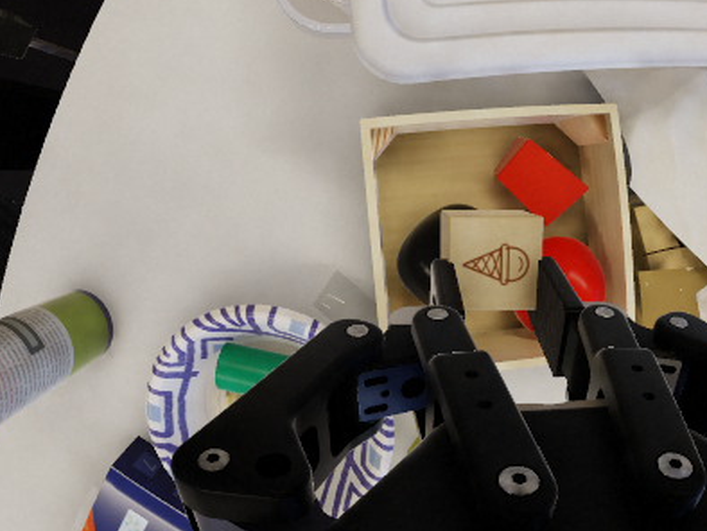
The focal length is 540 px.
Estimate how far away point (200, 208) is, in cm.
31.2
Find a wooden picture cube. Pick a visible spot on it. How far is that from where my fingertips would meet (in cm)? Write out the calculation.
Where the fingertips would meet: at (490, 284), depth ~ 17.0 cm
Wooden picture cube: at (481, 266), depth ~ 16.0 cm
Ahead = object depth - fingertip depth = 16.0 - 17.0 = -1.0 cm
Right of the fingertips ~ -0.5 cm
Down from the fingertips ~ -0.6 cm
Straight-line distance = sqrt(ahead**2 + right**2 + down**2) = sqrt((-1.0)**2 + (-0.5)**2 + (-0.6)**2) = 1.3 cm
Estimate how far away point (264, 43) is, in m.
0.299
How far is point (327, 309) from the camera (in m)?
0.319
